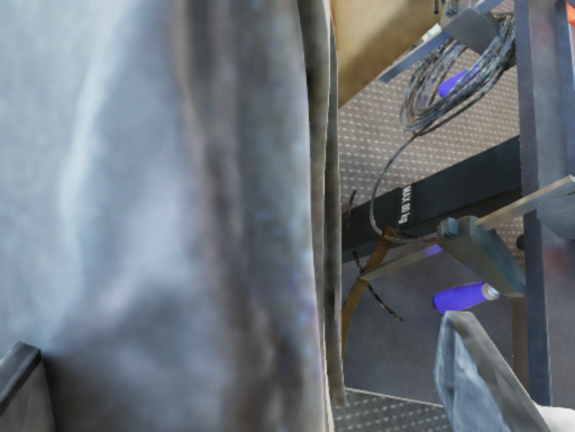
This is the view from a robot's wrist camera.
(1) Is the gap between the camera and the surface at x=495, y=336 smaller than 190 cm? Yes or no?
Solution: Yes
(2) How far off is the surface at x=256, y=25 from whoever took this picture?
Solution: 10.3 cm
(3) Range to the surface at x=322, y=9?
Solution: 15.4 cm
